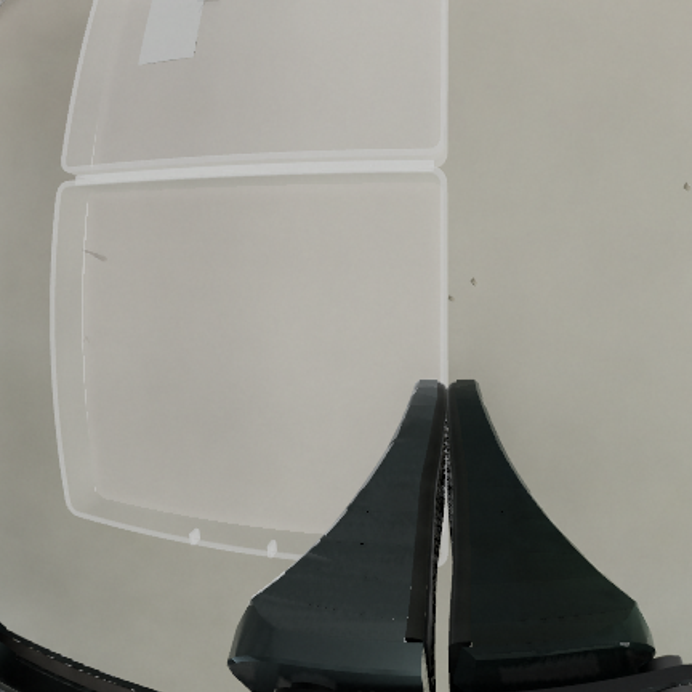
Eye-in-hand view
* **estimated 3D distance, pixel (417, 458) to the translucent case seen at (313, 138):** 0.08 m.
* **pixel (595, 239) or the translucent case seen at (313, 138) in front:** The translucent case seen at (313, 138).
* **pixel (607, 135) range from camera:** 0.15 m.
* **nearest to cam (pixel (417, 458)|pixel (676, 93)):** Pixel (417, 458).
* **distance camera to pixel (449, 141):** 0.16 m.
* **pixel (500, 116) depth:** 0.15 m.
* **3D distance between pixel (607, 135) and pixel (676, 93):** 0.03 m.
